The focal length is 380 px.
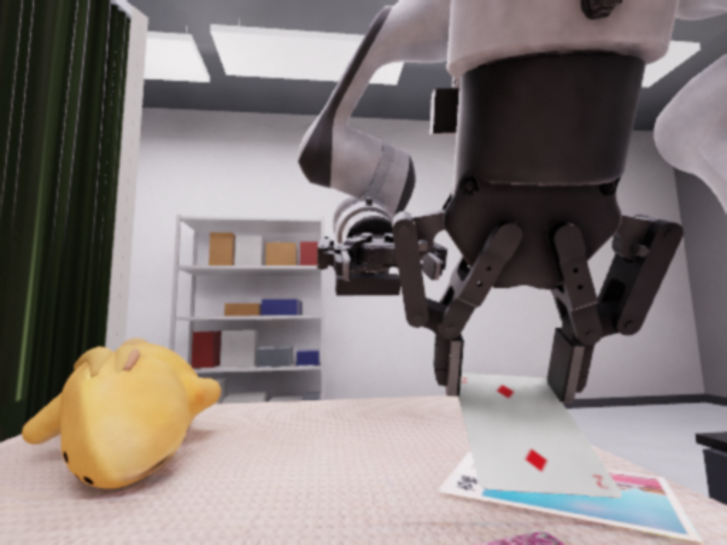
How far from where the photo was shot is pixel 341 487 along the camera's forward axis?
0.920 feet

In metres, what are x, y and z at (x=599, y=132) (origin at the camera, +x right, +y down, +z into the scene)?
(0.091, -0.054, 0.146)

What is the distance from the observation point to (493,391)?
0.221 meters

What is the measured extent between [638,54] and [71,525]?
0.382 m

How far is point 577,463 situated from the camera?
170mm

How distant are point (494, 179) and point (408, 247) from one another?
52mm

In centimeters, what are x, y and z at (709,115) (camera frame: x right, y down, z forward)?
(33.8, -15.3, 37.2)

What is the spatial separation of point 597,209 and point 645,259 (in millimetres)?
35

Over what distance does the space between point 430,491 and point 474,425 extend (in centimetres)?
11.0

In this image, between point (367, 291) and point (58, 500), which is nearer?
point (58, 500)

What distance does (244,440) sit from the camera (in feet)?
1.317

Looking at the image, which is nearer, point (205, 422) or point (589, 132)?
point (589, 132)

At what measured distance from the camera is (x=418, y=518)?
0.765 feet

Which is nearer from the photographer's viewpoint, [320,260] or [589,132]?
[589,132]

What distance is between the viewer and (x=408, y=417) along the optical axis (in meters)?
0.489

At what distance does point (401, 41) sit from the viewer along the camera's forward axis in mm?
500

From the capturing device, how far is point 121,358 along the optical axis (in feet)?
0.982
